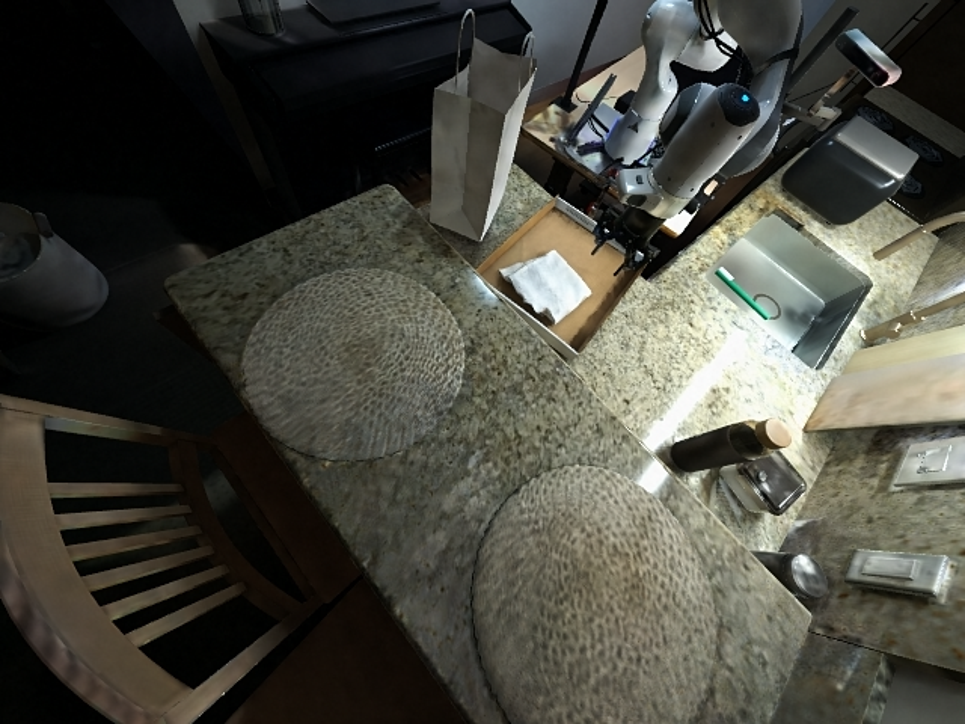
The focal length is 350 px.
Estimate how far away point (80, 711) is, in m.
1.04
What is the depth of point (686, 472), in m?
0.77
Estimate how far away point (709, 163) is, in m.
0.53
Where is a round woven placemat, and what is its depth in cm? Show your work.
Position in the image: (612, 563)
Edges: (472, 594), (711, 594)
Span in pixels = 711 − 472 = 239 px
Actual span ≈ 38.7 cm
Depth = focal length × actual span ÷ span in pixels = 350 × 38.7 ÷ 239 = 56.7 cm
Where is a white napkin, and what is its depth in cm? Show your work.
Position in the image: (542, 282)
Edges: (527, 261), (571, 311)
Span in pixels = √((571 − 527)² + (311 − 261)²) = 67 px
Actual span ≈ 17.4 cm
Depth = focal length × actual span ÷ span in pixels = 350 × 17.4 ÷ 67 = 90.9 cm
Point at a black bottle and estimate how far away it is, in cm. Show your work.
Position in the image: (710, 445)
Edges: (717, 428), (725, 465)
Span in pixels = √((725 − 717)² + (465 − 428)²) = 38 px
Actual span ≈ 7.2 cm
Depth = focal length × actual span ÷ span in pixels = 350 × 7.2 ÷ 38 = 66.3 cm
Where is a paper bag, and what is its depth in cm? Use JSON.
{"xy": [498, 100], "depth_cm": 81.9}
